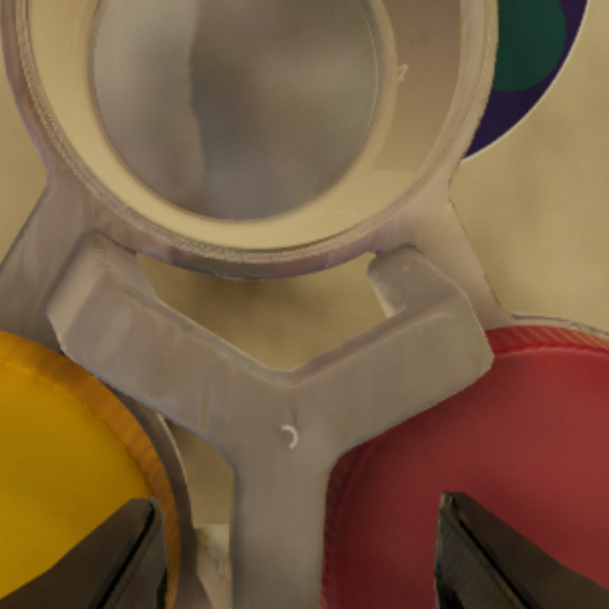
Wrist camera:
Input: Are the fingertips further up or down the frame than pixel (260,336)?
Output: down
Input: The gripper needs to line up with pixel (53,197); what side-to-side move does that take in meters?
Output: 0.048 to the left
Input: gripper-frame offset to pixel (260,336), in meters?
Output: 0.009 to the left; 0.023 down; 0.120 forward
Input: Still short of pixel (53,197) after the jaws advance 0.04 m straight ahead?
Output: yep
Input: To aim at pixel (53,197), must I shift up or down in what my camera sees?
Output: up
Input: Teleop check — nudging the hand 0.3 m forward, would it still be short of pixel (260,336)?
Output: nope
